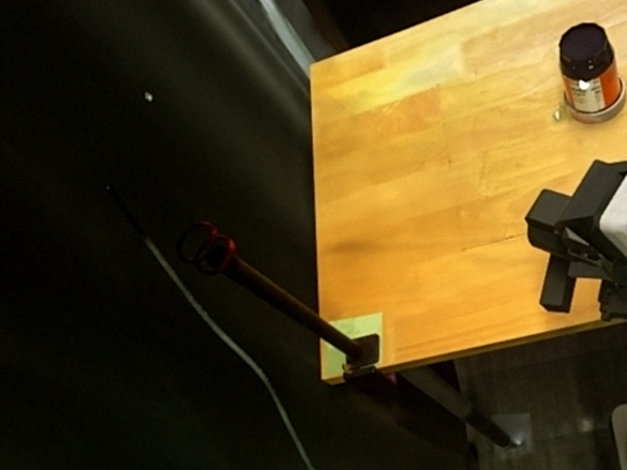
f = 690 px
does the jar located at (582, 61) sit closer to the lens than pixel (160, 392) does no
Say the depth of pixel (464, 405). Answer in inches. around 52.5 inches
Does the gap between the lens and pixel (588, 465) exceed 130 inches? no
Q: distance between pixel (401, 316) and the jar located at (582, 61)? Answer in inches. around 16.2 inches
How much distance separates the camera from pixel (401, 316)? Answer in inches. around 37.7 inches
does pixel (287, 111) sit further than 20 inches away from the lens yes
